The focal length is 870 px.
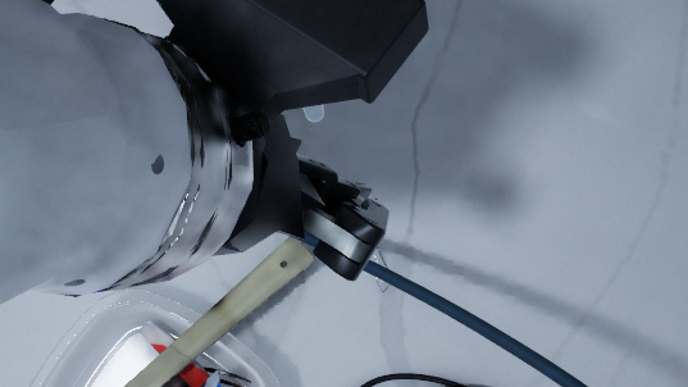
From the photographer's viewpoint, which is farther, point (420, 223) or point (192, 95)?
point (420, 223)

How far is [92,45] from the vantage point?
236mm

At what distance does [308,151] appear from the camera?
677mm

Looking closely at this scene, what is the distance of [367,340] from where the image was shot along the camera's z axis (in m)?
0.659

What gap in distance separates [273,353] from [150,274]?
38.4 cm

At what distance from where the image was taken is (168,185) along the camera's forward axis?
0.830 feet

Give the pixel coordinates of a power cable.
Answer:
(548, 372)

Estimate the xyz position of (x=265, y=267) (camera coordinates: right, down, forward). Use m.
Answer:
(-0.055, 0.052, 0.612)

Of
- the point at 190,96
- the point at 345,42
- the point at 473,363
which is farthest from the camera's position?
the point at 473,363

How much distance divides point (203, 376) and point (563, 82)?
356mm

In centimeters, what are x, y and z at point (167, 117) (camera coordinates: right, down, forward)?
(-5.1, -2.2, 25.3)

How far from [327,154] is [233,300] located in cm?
14.0

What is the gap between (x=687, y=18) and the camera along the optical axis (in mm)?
696

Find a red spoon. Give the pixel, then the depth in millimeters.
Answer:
(151, 337), 645 millimeters

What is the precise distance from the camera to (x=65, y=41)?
0.707ft

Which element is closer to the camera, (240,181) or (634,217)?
(240,181)

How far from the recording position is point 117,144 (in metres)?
0.227

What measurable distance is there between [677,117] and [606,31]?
0.088 metres

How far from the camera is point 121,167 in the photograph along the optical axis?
232 millimetres

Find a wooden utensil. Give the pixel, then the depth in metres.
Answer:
(273, 282), 0.611 metres
